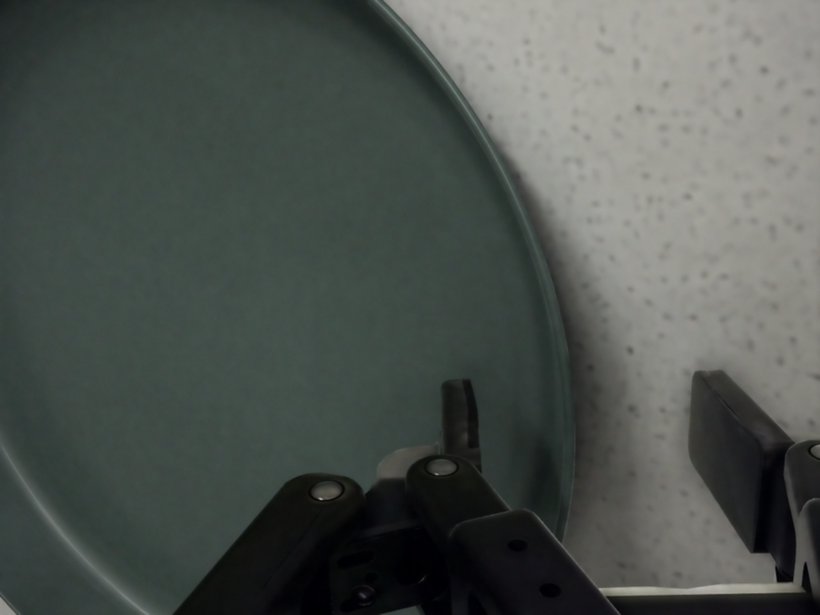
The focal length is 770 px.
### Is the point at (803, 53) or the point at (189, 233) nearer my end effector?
the point at (803, 53)

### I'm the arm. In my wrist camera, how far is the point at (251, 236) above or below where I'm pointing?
2.7 cm up

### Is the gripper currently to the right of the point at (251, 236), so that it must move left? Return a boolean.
true

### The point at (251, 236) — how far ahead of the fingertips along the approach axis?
approximately 5.5 cm

